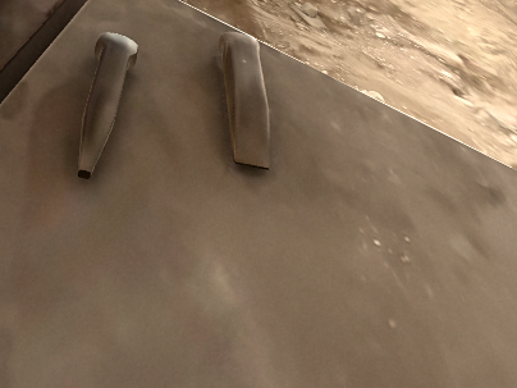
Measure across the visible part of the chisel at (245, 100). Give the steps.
Actual size ≈ 2.5 cm
Edges: (226, 103), (267, 98)
Size in the image = √((267 - 226)² + (103 - 98)²) = 41 px
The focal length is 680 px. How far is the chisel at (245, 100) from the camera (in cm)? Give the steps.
Depth = focal length × actual size / size in the image = 680 × 2.5 / 41 = 41.5 cm
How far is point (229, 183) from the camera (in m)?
0.386
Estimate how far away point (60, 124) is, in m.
0.360
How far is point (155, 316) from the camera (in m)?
0.309
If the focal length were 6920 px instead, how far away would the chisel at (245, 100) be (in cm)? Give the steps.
Depth = focal length × actual size / size in the image = 6920 × 2.5 / 41 = 422.0 cm
